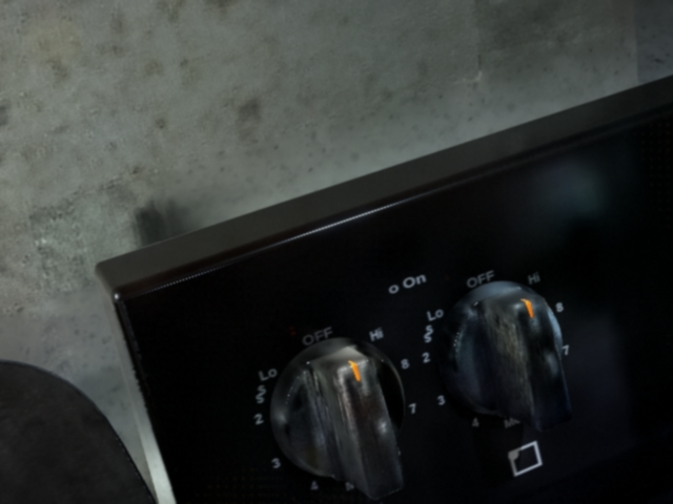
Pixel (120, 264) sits 46.0 cm from the camera.
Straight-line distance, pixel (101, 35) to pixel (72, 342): 14.2 cm.
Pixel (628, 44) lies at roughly 61.5 cm from the camera.
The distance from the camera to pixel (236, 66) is 53.4 cm.
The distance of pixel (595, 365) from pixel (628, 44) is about 19.1 cm.
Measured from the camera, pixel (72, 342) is 55.2 cm away.
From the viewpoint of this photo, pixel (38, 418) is 45.1 cm away.
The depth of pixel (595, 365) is 51.1 cm.
